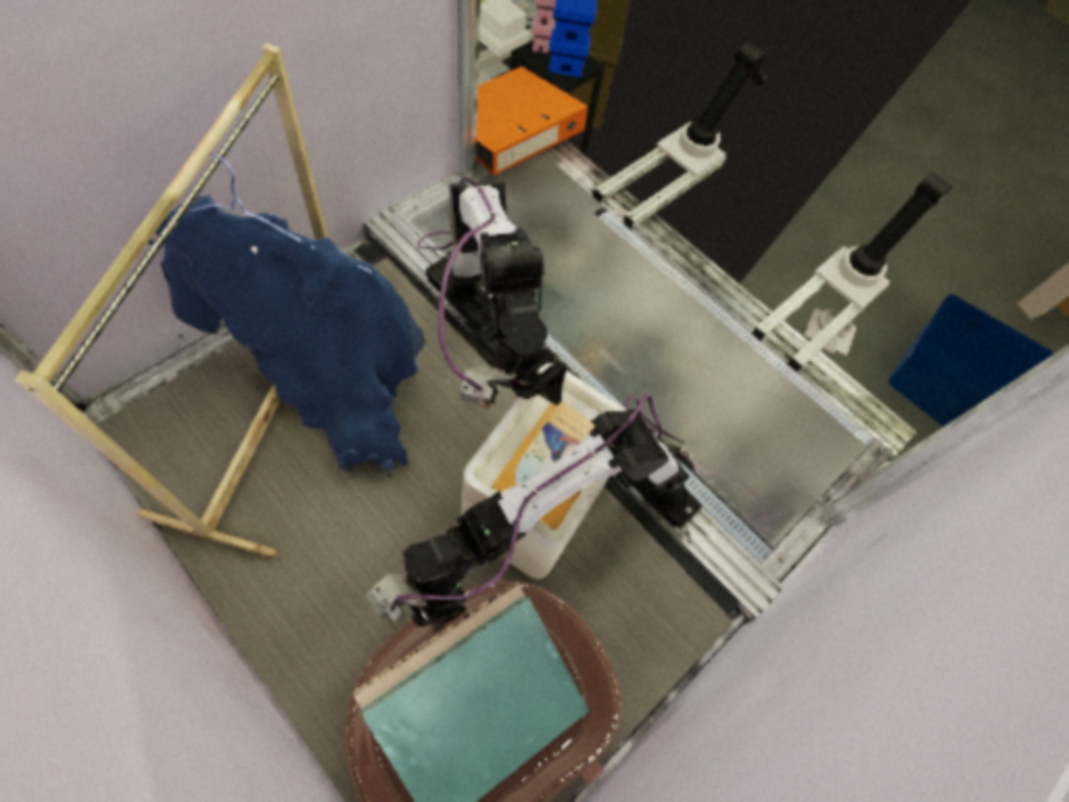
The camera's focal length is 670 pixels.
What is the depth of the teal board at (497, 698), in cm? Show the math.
Physical span ≈ 30.6 cm
Opposite edges: (397, 770), (559, 656)
Span in pixels = √((559 - 397)² + (770 - 656)²) = 198 px
Depth = focal length · physical span / span in pixels = 670 · 30.6 / 198 = 103.5 cm
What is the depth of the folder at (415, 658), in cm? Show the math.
Physical span ≈ 30.3 cm
Opposite edges: (357, 700), (519, 586)
Span in pixels = √((519 - 357)² + (700 - 586)²) = 198 px
Depth = focal length · physical span / span in pixels = 670 · 30.3 / 198 = 102.5 cm
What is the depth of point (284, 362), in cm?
130.0
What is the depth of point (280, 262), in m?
1.129
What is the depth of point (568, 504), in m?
1.100
